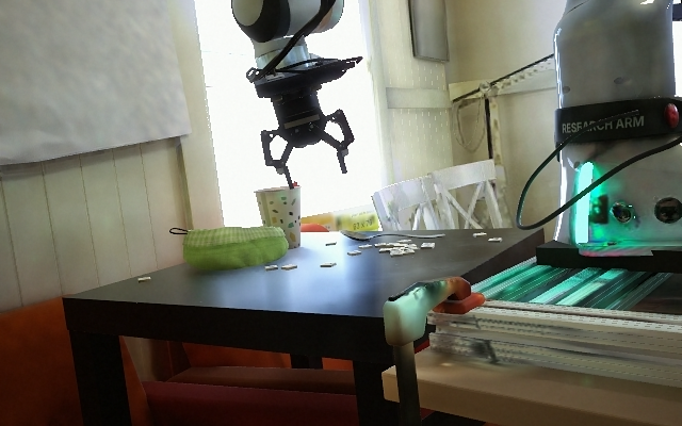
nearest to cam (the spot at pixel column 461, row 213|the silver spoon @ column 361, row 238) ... silver spoon @ column 361, row 238
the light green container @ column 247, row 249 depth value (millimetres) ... 1023
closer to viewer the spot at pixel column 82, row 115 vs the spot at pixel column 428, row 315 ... spot at pixel column 428, row 315
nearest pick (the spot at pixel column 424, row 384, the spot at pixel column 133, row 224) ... spot at pixel column 424, row 384
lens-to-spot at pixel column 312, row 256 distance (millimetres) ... 1073
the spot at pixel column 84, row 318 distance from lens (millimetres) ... 930
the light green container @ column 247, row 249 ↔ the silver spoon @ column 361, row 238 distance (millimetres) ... 248
